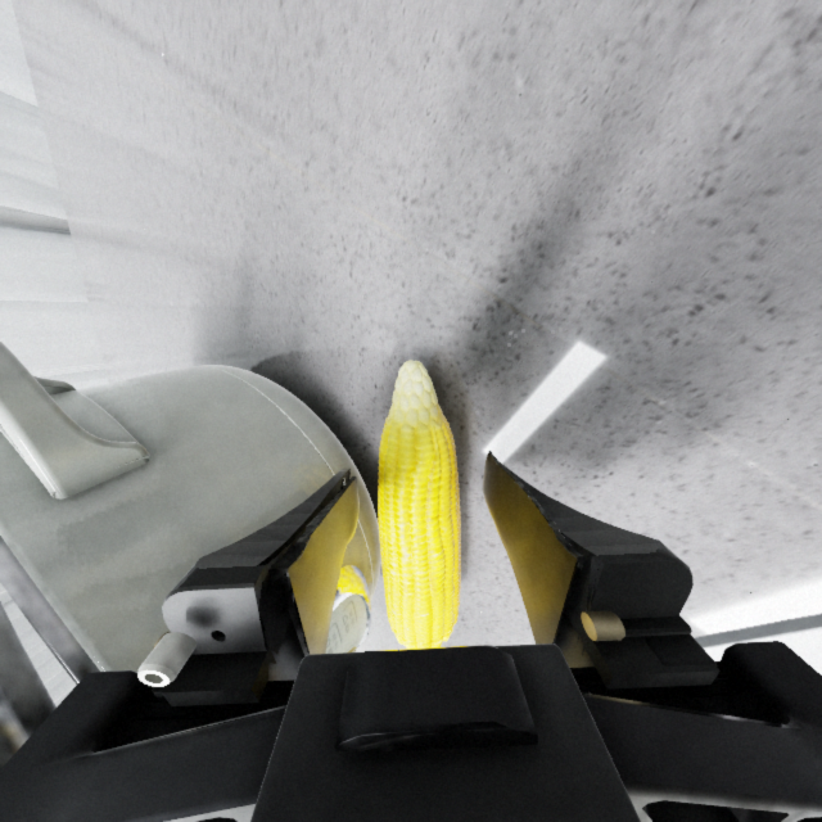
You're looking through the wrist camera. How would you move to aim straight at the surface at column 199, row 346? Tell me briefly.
Jog 20.8 cm to the left and 5.2 cm up.
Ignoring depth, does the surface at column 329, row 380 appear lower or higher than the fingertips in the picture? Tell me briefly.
The surface at column 329, row 380 is higher in the picture.
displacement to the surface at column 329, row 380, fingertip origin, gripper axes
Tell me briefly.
Roughly 6.2 cm to the left, 3.5 cm up and 6.6 cm forward.
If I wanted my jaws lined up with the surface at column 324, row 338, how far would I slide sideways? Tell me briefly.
It comes to 6.2 cm to the left.
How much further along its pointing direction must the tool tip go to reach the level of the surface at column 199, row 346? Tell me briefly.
Close to 14.0 cm.
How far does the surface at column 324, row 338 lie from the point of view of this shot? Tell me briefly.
I'd say 16.1 cm.
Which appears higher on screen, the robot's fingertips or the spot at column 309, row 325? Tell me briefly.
In the image, the spot at column 309, row 325 appears higher than the robot's fingertips.
